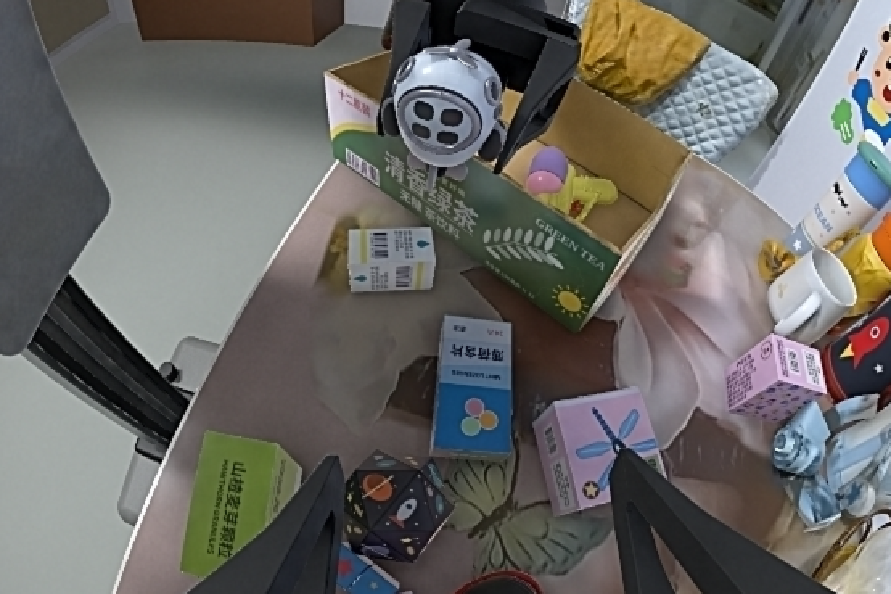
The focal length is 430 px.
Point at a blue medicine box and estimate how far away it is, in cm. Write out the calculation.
Position in the image: (483, 353)
Edges: (436, 385), (511, 391)
Size in the image = sqrt((511 - 436)**2 + (391 - 385)**2) = 75 px
Actual size ~ 5.1 cm
Depth = focal length * actual size / size in the image = 430 * 5.1 / 75 = 29.2 cm
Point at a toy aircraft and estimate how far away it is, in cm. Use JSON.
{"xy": [444, 90], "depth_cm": 15.8}
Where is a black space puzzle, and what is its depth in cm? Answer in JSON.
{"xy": [396, 488], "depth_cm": 21.0}
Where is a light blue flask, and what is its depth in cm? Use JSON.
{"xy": [890, 461], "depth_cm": 20.1}
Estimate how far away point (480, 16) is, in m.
0.199
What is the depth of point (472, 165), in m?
0.299
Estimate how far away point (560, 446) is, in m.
0.252
